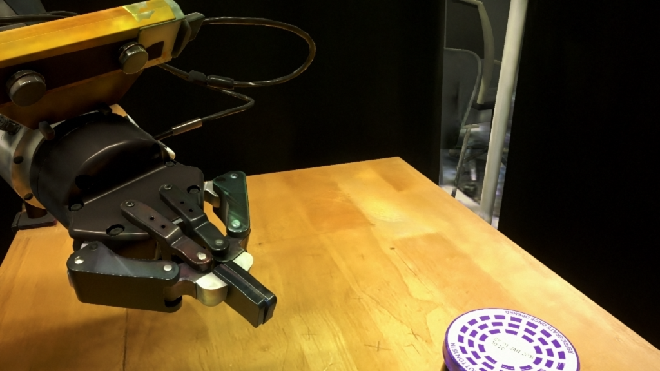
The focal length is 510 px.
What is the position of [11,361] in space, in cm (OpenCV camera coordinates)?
(-28.0, 15.5, 45.2)

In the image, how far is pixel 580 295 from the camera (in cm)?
53.2

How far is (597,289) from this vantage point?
0.880 meters

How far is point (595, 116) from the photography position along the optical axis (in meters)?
0.812

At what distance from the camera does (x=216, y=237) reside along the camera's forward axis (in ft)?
0.969

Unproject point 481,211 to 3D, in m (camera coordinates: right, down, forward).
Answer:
(0.366, 0.063, 1.246)

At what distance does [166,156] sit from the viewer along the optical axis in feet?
1.132

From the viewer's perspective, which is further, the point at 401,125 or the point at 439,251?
the point at 401,125

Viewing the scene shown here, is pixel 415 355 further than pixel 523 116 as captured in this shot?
No

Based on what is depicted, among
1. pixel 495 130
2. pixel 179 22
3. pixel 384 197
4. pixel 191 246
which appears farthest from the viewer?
pixel 495 130

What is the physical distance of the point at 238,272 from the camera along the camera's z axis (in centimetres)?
28.3

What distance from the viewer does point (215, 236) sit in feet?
0.973

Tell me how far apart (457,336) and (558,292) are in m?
0.318

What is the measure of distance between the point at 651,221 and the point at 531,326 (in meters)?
0.587

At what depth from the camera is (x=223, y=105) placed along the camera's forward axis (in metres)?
0.835

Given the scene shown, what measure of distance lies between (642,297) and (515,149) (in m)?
0.341

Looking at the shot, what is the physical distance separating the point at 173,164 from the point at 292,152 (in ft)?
1.863

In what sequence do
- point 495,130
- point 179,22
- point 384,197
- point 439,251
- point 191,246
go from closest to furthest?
point 191,246 < point 179,22 < point 439,251 < point 384,197 < point 495,130

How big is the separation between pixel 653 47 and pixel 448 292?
18.20 inches

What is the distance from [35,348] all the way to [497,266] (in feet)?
1.560

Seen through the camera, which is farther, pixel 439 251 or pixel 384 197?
pixel 384 197

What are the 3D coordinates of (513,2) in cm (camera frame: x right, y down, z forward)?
(37.1, -36.9, 103.9)

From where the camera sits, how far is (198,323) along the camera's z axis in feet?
1.635
